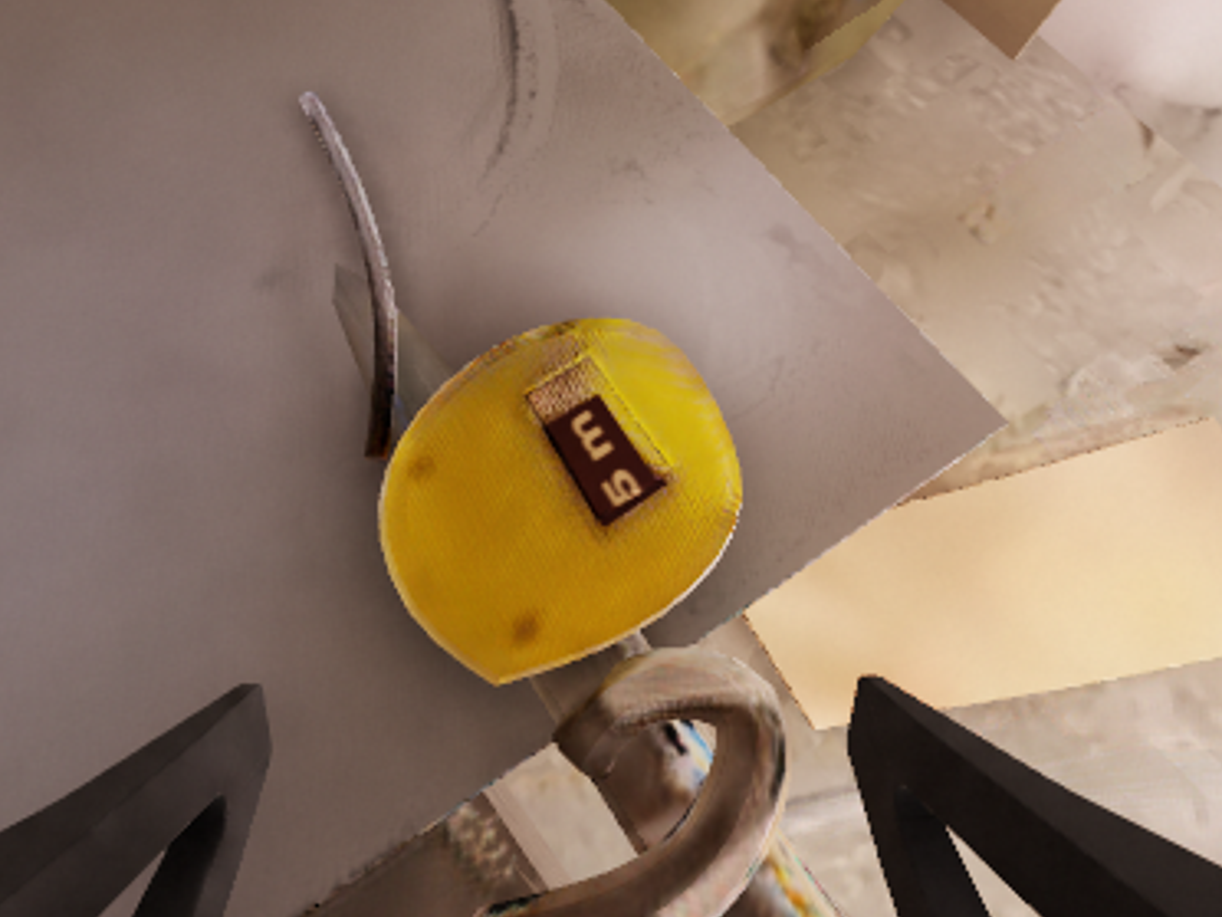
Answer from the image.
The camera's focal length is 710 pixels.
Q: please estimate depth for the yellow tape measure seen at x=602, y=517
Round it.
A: 15 cm
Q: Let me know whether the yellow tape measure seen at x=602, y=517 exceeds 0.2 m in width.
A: no
